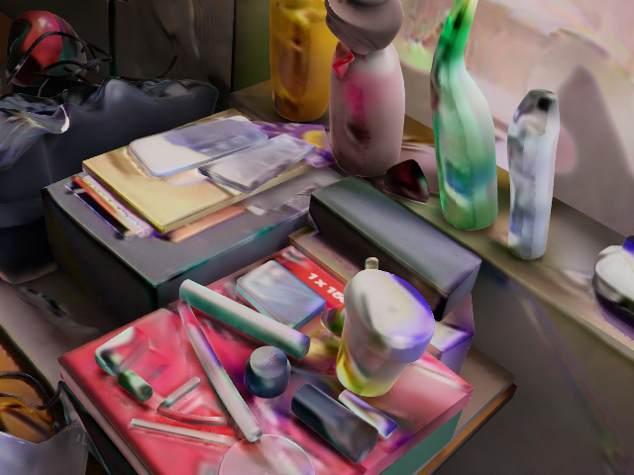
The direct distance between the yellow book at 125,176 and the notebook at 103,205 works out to 3.7 cm.
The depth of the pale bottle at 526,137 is 59.4 cm.
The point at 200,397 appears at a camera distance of 53.9 cm.
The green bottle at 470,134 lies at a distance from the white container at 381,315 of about 20.5 cm.
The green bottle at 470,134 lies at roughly 63.4 cm from the camera.
